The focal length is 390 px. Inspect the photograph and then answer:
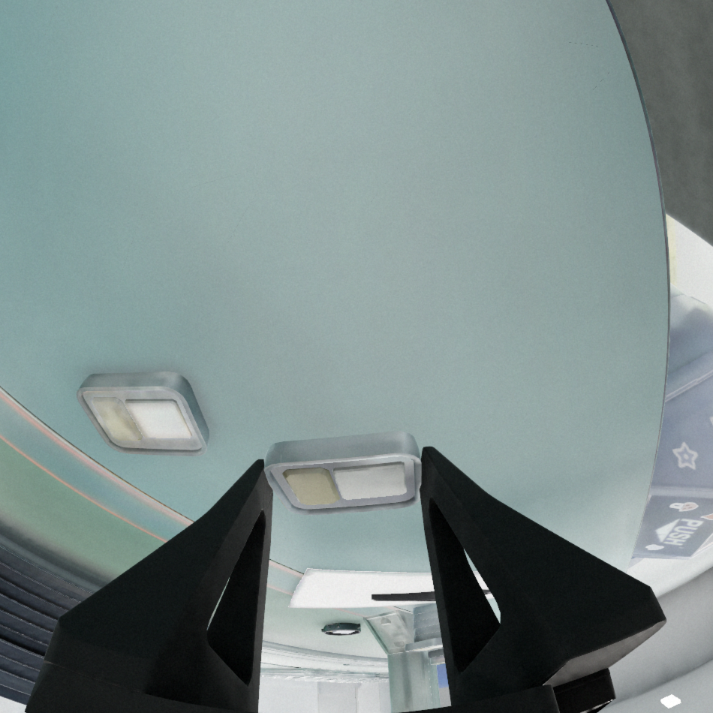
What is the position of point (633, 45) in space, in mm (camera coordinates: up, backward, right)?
(110, -82, 99)

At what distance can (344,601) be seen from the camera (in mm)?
279

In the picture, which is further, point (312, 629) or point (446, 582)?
point (312, 629)

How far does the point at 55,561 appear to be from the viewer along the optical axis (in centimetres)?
27.3

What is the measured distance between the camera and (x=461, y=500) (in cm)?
7.5

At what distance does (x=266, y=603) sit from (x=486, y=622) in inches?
11.87

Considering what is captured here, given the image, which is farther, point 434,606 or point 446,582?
point 434,606

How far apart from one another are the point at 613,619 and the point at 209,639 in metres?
0.09

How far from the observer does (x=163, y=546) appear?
61 millimetres

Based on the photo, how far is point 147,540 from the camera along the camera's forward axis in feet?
0.69

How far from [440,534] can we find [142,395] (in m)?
0.10

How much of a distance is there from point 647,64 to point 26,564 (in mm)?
497

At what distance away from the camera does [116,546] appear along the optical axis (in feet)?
0.73

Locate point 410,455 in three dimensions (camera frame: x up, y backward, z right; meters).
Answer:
(-0.025, -0.098, 0.014)

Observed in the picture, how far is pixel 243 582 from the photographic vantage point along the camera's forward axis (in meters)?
0.09

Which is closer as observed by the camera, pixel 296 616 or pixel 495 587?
pixel 495 587

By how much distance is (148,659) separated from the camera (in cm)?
3.4
